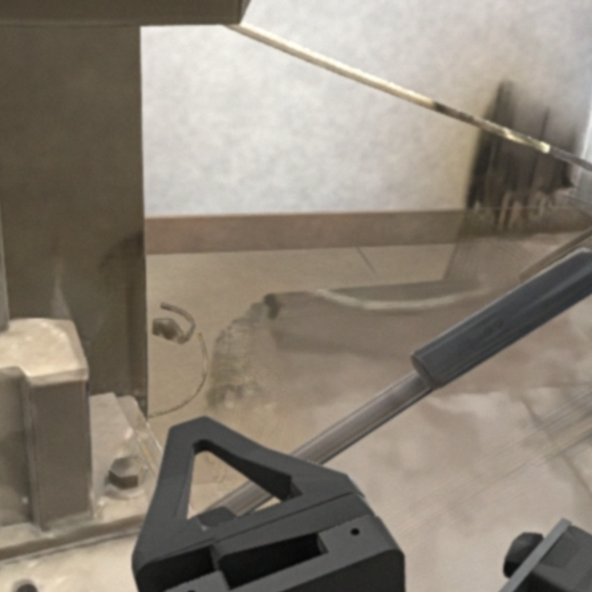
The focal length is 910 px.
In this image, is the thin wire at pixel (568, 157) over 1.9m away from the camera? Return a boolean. false
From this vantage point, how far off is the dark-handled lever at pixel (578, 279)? 0.424m
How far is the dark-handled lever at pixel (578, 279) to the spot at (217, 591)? 0.264m
